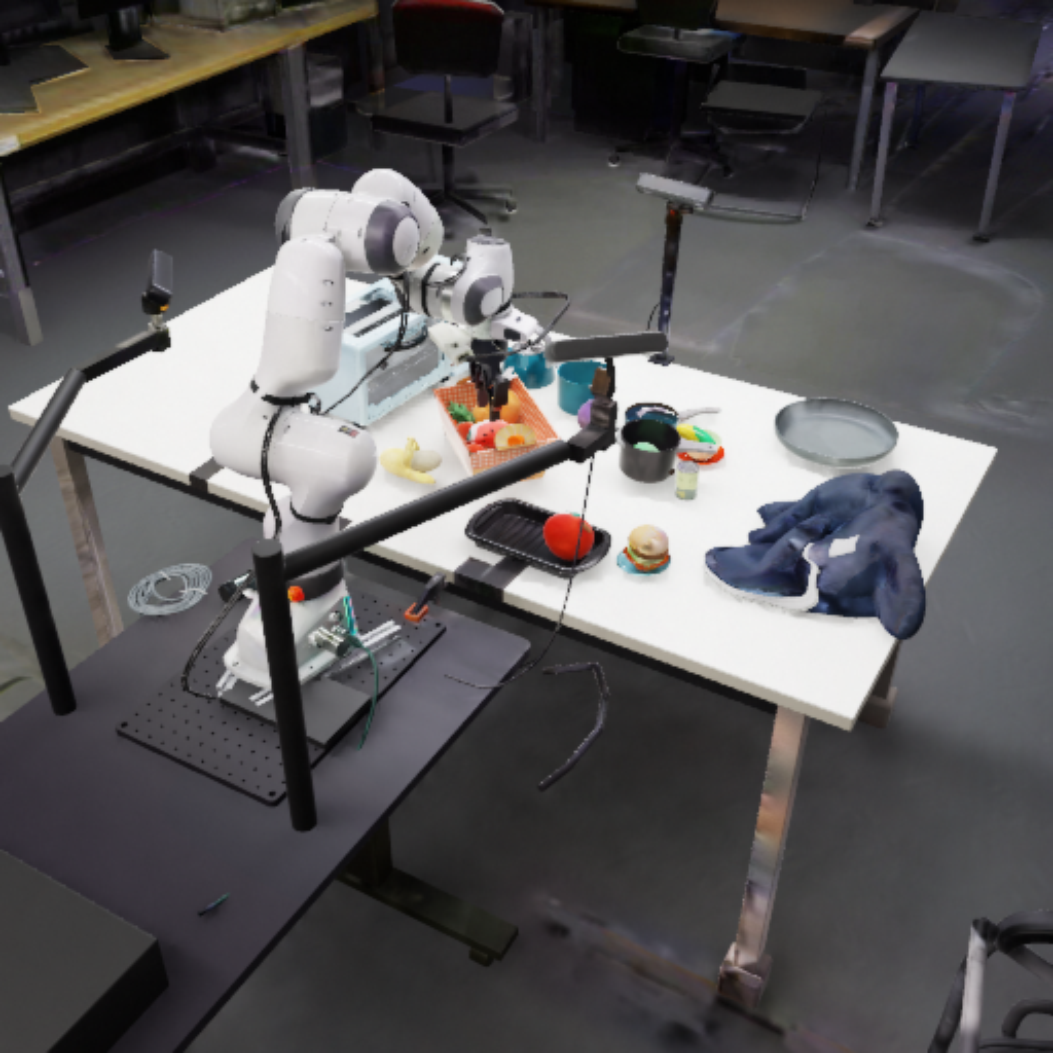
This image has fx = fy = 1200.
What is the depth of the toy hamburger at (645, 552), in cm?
201.7
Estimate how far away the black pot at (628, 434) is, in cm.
227.8
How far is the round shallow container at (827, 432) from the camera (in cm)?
236.2
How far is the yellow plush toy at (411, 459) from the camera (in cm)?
232.7
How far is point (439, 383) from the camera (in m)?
2.63
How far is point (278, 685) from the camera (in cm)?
149.2
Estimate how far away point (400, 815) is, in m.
2.61
